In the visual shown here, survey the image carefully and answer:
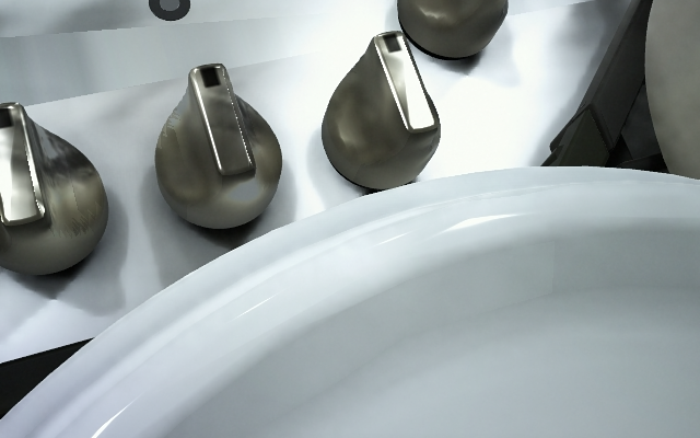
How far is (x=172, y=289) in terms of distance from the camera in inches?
4.07

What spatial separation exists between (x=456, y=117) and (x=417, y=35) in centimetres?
3.7

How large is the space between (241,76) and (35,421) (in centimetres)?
21.5

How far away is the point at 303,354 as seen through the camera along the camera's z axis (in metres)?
0.089

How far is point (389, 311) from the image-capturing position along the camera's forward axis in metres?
0.094

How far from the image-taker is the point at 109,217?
0.865 feet

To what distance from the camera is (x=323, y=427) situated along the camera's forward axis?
0.306ft

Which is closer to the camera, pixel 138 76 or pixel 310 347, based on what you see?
pixel 310 347

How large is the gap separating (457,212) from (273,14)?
228 mm

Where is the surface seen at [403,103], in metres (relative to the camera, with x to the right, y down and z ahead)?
(0.018, -0.038, 0.245)

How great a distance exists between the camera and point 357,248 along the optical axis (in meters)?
0.093

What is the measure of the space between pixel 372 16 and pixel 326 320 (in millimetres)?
245

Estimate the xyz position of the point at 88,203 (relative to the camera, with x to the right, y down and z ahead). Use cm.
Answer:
(-8.5, -0.5, 24.1)

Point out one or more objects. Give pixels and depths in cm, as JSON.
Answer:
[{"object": "hob knob", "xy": [369, 114], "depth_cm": 26.3}]

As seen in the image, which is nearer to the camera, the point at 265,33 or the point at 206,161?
the point at 206,161

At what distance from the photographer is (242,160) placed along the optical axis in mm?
228

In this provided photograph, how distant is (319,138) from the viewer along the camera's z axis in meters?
0.290
